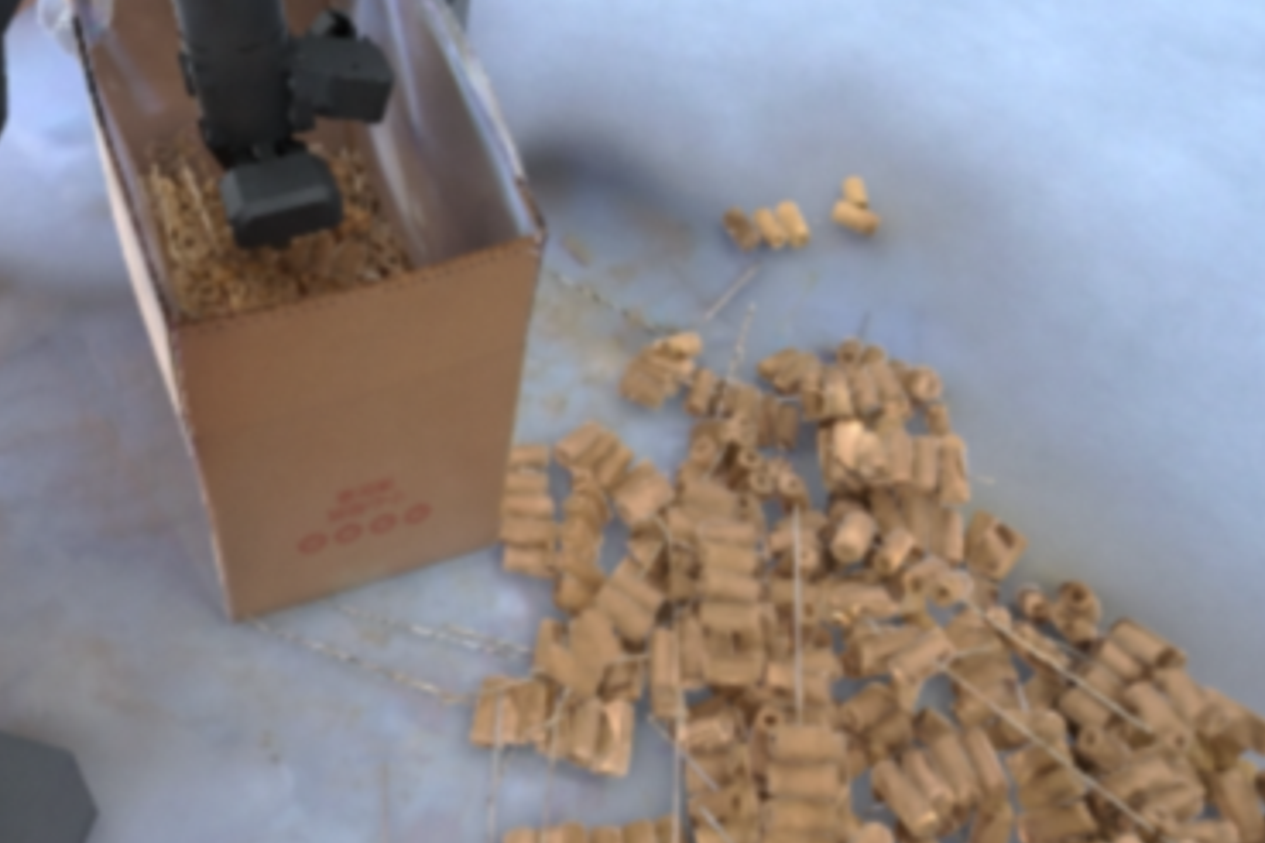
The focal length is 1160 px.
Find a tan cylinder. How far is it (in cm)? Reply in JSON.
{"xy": [827, 399], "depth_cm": 88.8}
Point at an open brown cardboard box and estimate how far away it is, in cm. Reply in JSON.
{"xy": [334, 385], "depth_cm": 62.3}
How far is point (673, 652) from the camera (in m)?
0.758
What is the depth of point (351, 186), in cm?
95.6
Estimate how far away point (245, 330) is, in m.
0.559
